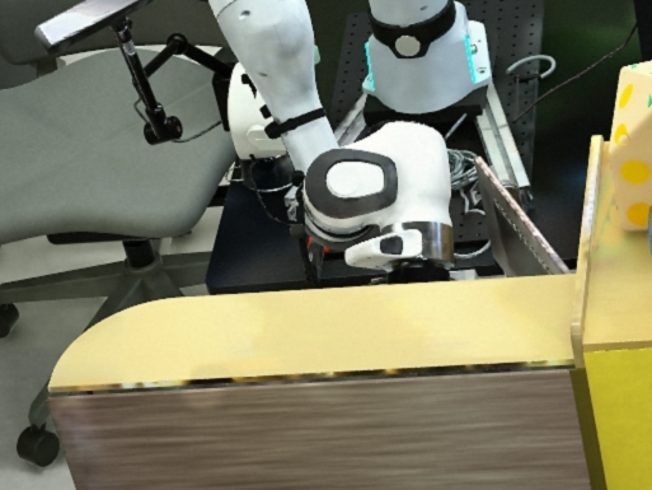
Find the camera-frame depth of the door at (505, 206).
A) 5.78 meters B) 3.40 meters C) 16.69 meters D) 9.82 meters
B
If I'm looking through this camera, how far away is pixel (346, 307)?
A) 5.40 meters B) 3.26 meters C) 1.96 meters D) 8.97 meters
B
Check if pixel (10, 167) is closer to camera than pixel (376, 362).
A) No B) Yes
A
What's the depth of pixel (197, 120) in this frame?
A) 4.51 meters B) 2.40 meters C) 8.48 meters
A
